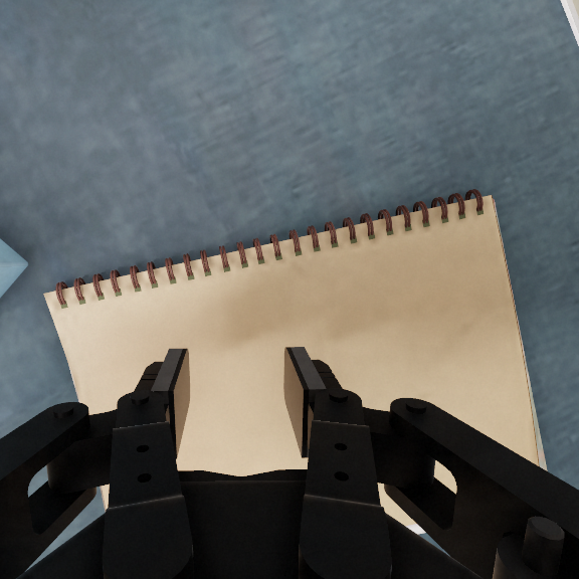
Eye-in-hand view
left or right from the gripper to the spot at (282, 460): Right
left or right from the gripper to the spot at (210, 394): Left
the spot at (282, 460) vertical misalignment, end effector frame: Down: 58mm
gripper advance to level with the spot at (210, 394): 39mm
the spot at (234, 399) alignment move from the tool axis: Left: 0mm / down: 29mm
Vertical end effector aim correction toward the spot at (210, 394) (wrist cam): Down
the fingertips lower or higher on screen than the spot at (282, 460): Higher
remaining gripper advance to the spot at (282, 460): 35mm
